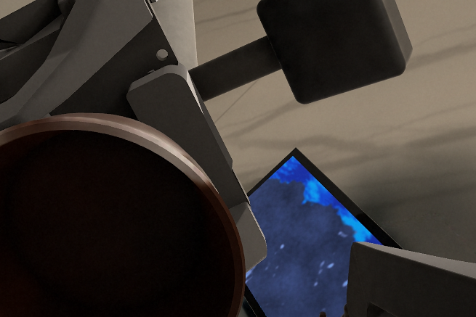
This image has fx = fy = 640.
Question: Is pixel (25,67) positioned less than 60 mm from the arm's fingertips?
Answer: No.

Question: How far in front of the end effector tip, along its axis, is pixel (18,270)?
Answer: Roughly 27 mm.

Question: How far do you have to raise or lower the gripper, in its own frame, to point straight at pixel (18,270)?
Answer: 15 mm down.

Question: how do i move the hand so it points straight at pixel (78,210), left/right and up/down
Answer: 15 mm to the left, 1 mm up.

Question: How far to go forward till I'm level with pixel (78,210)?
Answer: Roughly 28 mm.

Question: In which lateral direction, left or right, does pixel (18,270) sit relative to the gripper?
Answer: Left.

